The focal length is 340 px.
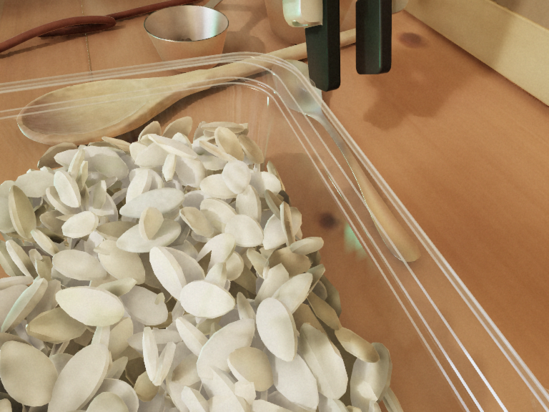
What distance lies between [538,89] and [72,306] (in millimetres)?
321

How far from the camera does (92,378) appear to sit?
8.4 centimetres

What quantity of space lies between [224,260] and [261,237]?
0.01m

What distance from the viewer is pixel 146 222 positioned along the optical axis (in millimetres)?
102

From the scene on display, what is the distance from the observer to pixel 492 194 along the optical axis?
0.637ft

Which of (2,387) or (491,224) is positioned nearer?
(2,387)

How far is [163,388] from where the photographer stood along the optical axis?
0.09 meters

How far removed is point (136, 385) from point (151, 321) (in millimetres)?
20

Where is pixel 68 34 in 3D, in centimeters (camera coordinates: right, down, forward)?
(-17.3, -14.4, 28.4)

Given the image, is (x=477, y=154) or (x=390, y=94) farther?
(x=390, y=94)

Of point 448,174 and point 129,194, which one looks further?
point 448,174

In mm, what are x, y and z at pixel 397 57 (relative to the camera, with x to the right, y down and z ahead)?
(105, -128, 291)

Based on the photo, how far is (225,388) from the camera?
0.08 meters

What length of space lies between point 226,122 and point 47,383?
0.10m

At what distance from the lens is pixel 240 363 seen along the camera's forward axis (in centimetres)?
8.0

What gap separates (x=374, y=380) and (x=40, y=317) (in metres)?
0.09

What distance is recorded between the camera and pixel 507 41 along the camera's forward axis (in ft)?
0.87

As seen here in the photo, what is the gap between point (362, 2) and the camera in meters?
0.17

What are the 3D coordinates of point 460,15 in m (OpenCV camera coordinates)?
(0.163, -0.168, 0.297)

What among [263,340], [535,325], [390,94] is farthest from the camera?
[390,94]

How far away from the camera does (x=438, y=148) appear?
217 mm

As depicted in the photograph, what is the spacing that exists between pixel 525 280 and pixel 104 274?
0.596ft

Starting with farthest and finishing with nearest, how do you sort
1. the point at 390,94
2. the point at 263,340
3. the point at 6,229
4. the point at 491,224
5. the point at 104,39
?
the point at 104,39 > the point at 390,94 > the point at 491,224 > the point at 6,229 > the point at 263,340
